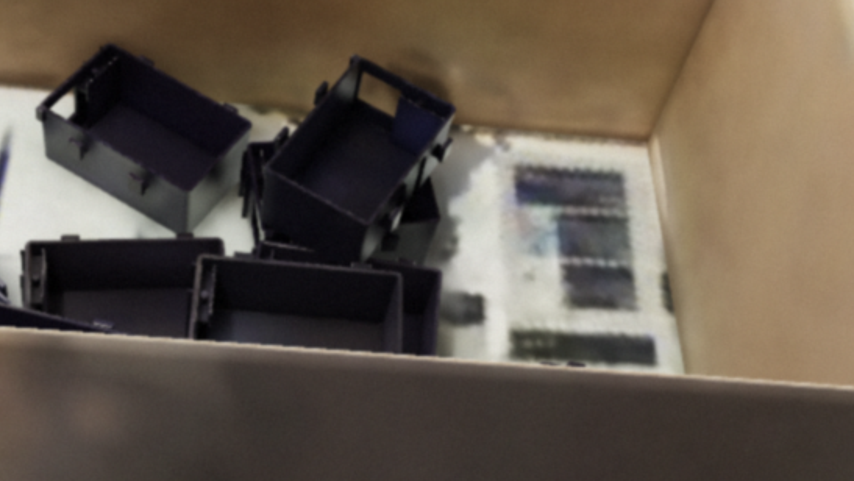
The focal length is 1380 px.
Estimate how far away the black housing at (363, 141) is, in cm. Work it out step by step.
Physical size: about 13.6 cm
Edges: (306, 246), (400, 76)
Apparent size = sqrt((400 - 306)^2 + (246 - 76)^2) = 194 px
Distance from the camera = focal length * physical size / apparent size = 1380 * 13.6 / 194 = 96.7 cm
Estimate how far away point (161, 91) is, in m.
0.988
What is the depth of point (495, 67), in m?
1.034
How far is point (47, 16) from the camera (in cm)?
96.2
